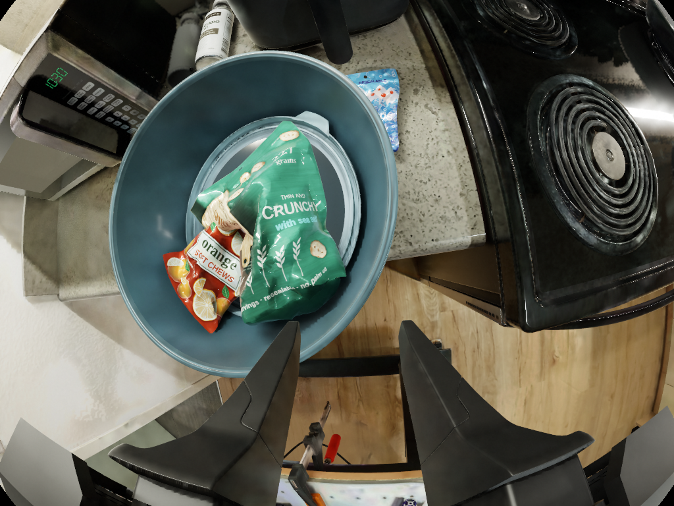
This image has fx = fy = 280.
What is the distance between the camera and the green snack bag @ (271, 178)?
23 centimetres
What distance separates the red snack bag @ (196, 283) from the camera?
26 centimetres
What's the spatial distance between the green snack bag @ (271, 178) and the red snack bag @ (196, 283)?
13 centimetres
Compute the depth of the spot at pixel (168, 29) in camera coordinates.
26 centimetres
